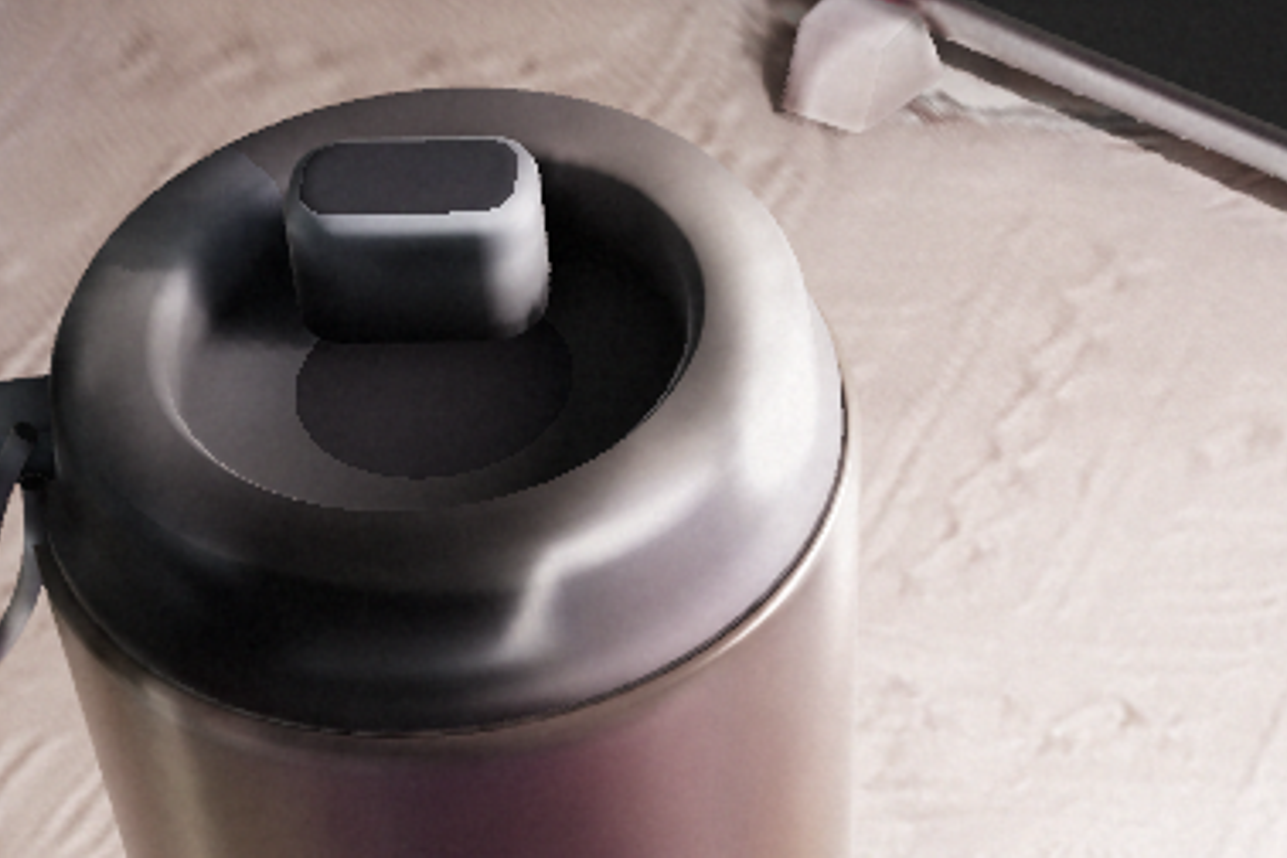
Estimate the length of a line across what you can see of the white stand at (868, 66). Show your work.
Actual size ≈ 2.5 cm
Opposite edges: (797, 43), (929, 87)
Size in the image = √((929 − 797)² + (87 − 43)²) = 139 px
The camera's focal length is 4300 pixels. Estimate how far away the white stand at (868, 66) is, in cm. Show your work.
Distance = focal length × actual size / size in the image = 4300 × 2.5 / 139 = 77.3 cm
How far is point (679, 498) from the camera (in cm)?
43.2
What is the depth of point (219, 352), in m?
0.47
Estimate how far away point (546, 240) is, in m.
0.48
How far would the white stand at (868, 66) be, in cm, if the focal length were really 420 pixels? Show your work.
Distance = focal length × actual size / size in the image = 420 × 2.5 / 139 = 7.6 cm
